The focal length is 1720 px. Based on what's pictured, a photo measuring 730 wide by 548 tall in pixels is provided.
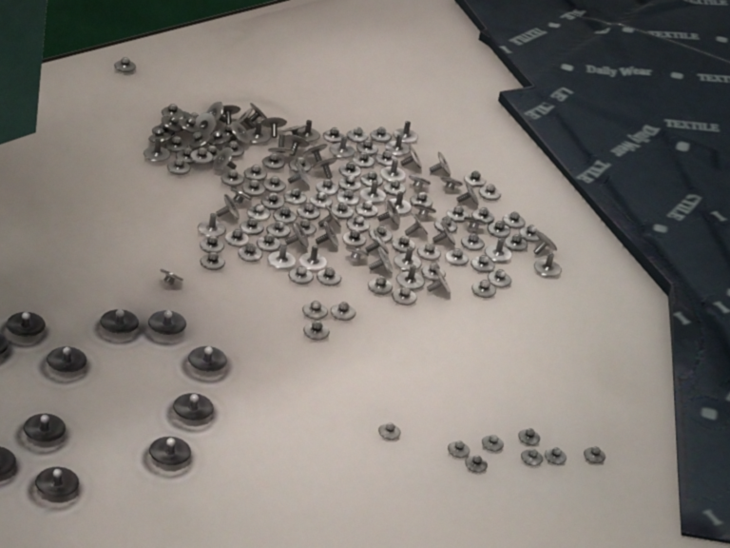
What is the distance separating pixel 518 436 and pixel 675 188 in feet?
0.527

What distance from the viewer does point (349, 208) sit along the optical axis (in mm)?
609

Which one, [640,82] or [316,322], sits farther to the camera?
[640,82]

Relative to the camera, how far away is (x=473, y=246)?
0.600m

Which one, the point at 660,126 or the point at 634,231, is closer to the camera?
the point at 634,231

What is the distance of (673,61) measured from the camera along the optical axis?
0.717 meters

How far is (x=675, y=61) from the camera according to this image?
0.717 metres

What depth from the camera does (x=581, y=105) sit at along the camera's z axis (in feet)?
2.246

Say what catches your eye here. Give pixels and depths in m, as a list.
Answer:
- metal snap cap (72, 362): 0.519 m

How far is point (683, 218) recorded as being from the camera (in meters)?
0.625

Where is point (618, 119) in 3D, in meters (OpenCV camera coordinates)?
(0.100, -0.061, 0.679)

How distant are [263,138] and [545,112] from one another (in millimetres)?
117

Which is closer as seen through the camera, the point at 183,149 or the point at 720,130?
the point at 183,149

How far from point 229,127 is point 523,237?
117mm

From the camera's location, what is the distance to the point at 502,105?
68.6cm

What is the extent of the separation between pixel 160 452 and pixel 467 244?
157 millimetres

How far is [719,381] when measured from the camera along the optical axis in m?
0.555

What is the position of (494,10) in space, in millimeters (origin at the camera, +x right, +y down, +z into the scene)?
(56, -114, 745)
